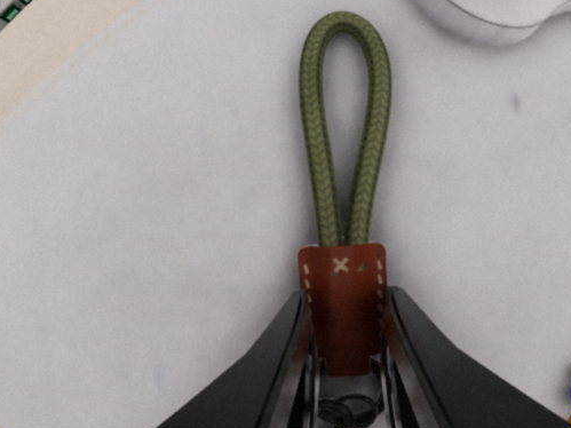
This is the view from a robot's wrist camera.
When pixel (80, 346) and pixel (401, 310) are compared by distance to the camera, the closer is pixel (401, 310).
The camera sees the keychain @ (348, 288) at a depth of 92 mm.
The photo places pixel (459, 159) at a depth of 97 mm.
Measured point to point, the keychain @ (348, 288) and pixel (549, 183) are 74 mm apart.
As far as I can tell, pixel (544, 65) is 92 mm from the camera.
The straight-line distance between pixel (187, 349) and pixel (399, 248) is 74 mm.
